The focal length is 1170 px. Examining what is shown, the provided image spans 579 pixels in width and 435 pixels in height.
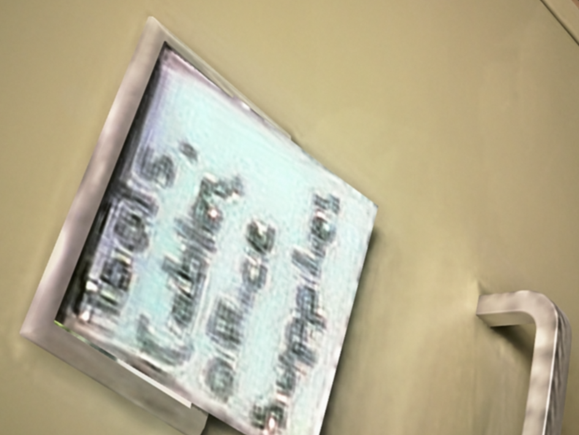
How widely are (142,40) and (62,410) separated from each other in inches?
3.55

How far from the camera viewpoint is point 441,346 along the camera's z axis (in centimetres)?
34.0

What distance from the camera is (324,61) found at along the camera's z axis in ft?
1.073

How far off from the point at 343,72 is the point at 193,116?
0.065m

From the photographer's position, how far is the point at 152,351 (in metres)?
0.258

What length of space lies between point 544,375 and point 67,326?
144mm

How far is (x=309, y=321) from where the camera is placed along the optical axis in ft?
0.957

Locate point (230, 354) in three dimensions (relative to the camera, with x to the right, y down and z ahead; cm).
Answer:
(-1.4, 3.2, 27.2)

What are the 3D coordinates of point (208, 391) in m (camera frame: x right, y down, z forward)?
(-0.018, 0.040, 0.266)

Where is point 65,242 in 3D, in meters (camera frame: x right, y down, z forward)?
(-0.048, 0.005, 0.248)

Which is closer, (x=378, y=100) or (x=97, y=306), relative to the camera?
(x=97, y=306)

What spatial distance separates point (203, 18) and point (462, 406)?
136 millimetres

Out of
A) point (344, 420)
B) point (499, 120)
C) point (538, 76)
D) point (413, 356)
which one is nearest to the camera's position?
point (344, 420)

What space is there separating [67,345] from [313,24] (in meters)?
0.128

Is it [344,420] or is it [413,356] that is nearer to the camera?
[344,420]

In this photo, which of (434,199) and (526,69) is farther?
(526,69)

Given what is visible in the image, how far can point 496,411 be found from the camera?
1.161 ft

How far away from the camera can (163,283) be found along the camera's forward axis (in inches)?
10.41

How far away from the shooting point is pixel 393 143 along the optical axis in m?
0.343

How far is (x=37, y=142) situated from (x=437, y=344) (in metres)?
0.142

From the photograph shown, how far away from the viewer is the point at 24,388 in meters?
0.236

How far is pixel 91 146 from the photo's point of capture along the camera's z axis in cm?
26.0

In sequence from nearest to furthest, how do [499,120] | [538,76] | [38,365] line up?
[38,365], [499,120], [538,76]
